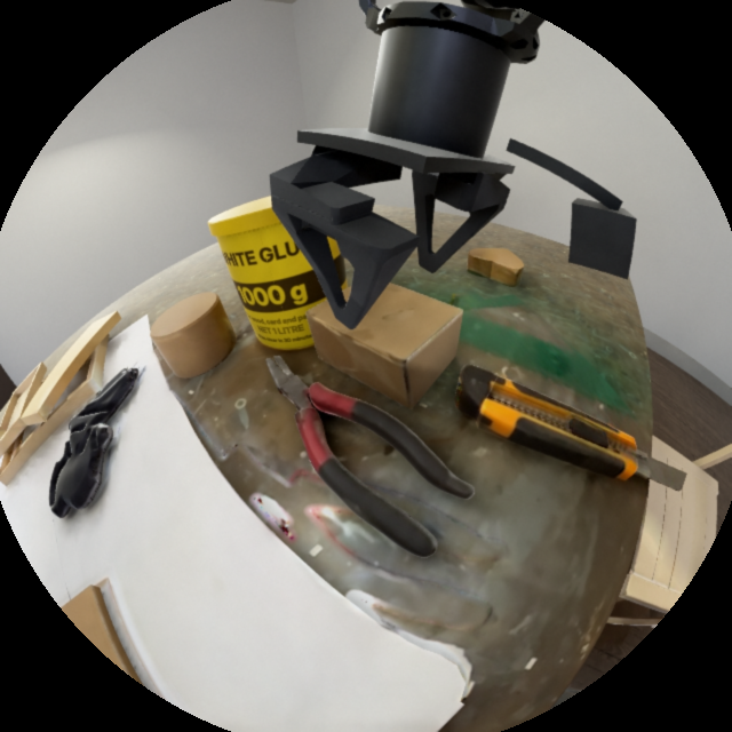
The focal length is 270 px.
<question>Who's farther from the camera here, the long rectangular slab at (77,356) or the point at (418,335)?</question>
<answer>long rectangular slab at (77,356)</answer>
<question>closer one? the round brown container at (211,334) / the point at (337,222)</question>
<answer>point at (337,222)</answer>
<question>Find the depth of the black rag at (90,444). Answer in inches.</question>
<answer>5.9</answer>
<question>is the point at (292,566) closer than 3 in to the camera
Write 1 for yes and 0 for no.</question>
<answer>0</answer>
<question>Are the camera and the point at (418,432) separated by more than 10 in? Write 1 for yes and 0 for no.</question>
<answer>0</answer>
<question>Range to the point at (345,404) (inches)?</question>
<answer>6.7</answer>
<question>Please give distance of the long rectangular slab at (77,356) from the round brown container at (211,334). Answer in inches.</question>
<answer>11.4</answer>
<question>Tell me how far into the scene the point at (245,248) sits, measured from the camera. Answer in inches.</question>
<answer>6.7</answer>
